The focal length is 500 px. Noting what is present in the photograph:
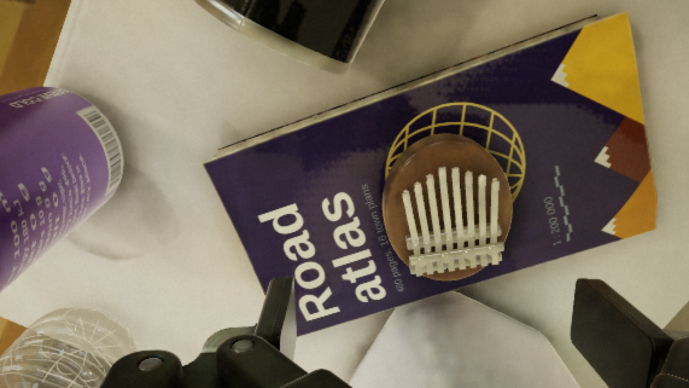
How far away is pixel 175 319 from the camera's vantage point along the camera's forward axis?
285 millimetres

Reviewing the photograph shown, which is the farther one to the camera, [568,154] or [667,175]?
[667,175]

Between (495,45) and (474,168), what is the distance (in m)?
0.067

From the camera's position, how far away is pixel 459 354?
0.218m

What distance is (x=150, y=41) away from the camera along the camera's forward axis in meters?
0.231

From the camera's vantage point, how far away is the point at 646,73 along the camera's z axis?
240 mm

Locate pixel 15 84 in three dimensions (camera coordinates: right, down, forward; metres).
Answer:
(-0.593, -0.198, 0.880)

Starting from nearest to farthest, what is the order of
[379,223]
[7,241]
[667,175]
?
[7,241], [379,223], [667,175]

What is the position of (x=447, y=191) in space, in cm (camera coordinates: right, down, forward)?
(4.2, -0.1, 20.4)

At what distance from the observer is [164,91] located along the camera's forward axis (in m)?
0.239

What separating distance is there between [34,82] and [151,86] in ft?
2.645

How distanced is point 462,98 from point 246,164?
9.9cm

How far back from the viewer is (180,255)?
27.1cm

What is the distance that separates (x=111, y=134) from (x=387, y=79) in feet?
0.438

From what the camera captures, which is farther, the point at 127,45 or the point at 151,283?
the point at 151,283

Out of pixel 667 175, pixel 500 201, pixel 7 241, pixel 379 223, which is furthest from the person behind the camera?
pixel 667 175

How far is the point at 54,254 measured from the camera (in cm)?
26.9

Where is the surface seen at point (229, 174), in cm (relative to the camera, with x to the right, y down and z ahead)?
(-5.2, -0.9, 22.4)

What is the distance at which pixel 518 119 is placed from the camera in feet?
0.716

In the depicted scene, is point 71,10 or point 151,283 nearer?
point 71,10

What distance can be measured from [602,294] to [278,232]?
141mm

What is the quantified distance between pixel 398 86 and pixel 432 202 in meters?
0.065

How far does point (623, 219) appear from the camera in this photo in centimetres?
23.6
